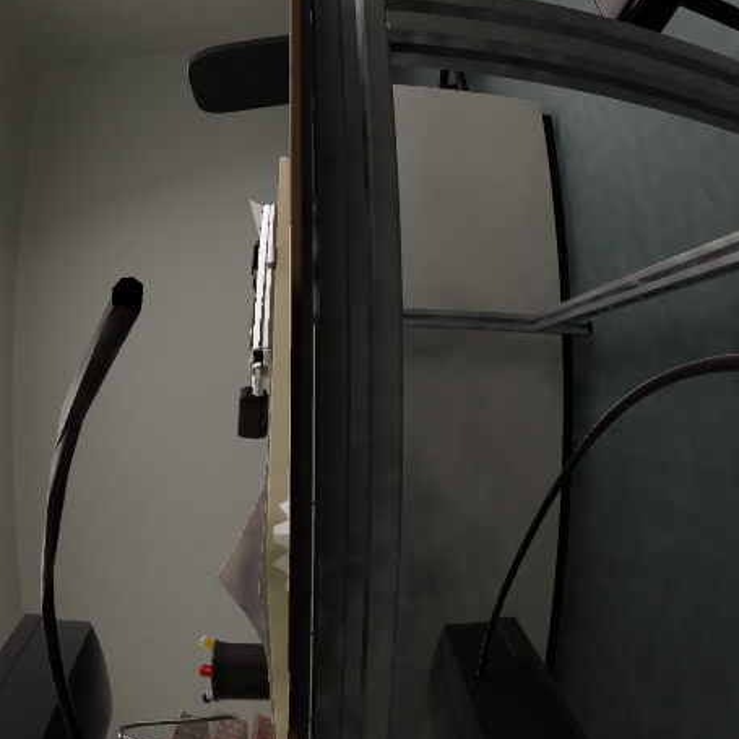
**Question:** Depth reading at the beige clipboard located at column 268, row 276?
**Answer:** 0.175 m.

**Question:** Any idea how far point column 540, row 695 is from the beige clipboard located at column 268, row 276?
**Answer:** 0.138 m.

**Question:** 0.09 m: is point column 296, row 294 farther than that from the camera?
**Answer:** Yes.

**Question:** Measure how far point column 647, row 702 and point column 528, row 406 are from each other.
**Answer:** 0.760 m.

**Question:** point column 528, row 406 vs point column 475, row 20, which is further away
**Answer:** Point column 528, row 406.

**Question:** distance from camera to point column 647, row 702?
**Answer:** 1.002 m.

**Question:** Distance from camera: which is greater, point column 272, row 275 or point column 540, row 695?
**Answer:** Point column 272, row 275.

